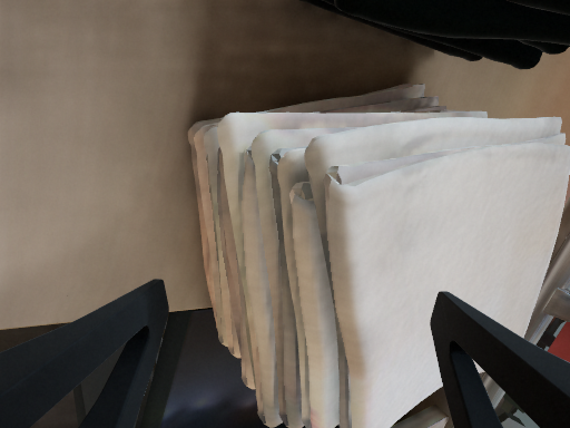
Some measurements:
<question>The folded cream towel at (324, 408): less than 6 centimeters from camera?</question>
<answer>nope</answer>
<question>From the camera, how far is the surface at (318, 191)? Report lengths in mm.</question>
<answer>Depth: 100 millimeters.</answer>
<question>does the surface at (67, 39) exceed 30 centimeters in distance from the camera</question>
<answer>nope</answer>
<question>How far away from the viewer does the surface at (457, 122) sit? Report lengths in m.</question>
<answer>The depth is 0.136 meters.</answer>
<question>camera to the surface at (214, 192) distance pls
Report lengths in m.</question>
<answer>0.184 meters from the camera.</answer>
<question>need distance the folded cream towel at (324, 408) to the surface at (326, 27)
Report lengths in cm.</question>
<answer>20.1 centimeters or so.</answer>
